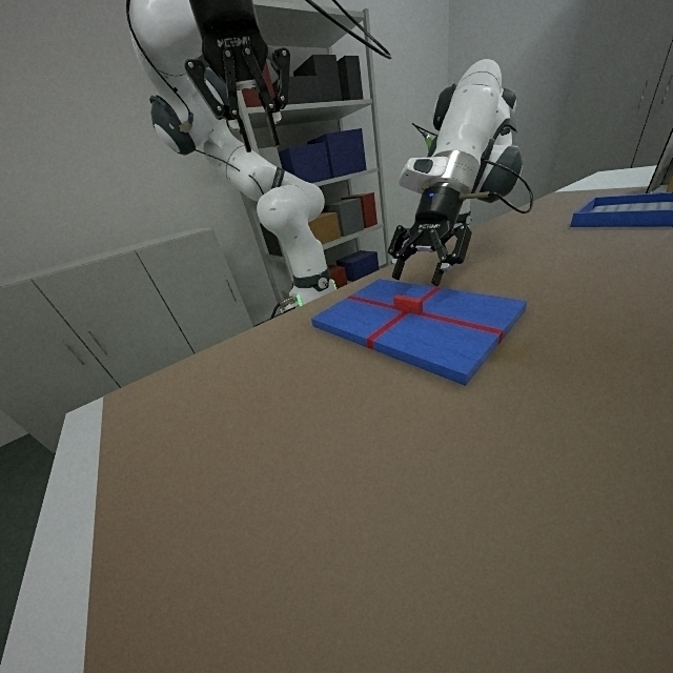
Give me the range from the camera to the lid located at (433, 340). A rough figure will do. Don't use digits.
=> Forty-two centimetres
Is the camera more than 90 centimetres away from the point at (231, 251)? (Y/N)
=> Y
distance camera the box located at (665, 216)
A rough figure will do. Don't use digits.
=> Sixty-six centimetres
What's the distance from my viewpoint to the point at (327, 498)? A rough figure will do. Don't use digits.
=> Twenty-seven centimetres
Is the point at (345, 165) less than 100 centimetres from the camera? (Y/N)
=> N
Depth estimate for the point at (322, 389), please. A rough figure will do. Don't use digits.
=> Forty centimetres
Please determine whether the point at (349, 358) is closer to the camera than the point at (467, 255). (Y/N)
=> Y
